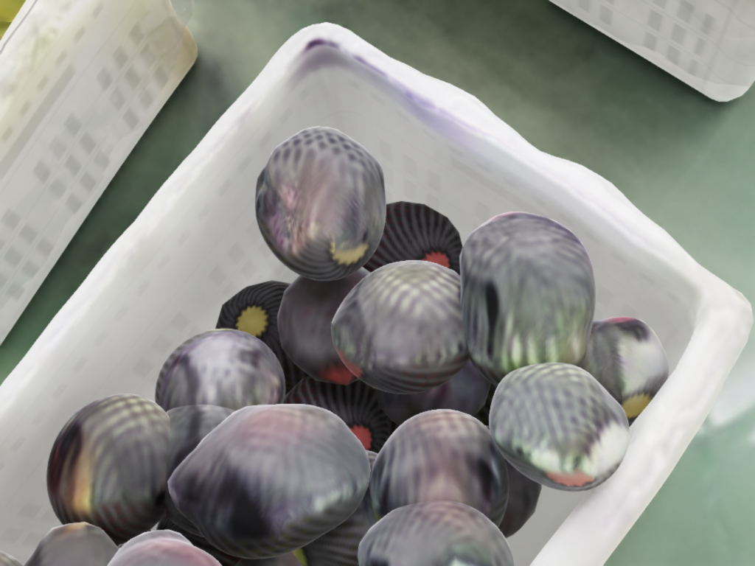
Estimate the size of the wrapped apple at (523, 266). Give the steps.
Actual span: about 10.1 cm
Opposite edges: (515, 211), (538, 363)
Span in pixels = sqrt((538 - 515)^2 + (363 - 211)^2) = 154 px
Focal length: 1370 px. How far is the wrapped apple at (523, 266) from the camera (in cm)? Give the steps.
Distance = focal length * actual span / span in pixels = 1370 * 10.1 / 154 = 89.9 cm
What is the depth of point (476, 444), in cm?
83.5
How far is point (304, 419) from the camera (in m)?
0.840
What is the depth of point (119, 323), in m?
0.908
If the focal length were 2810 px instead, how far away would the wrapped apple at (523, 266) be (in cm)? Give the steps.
Distance = focal length * actual span / span in pixels = 2810 * 10.1 / 154 = 184.3 cm
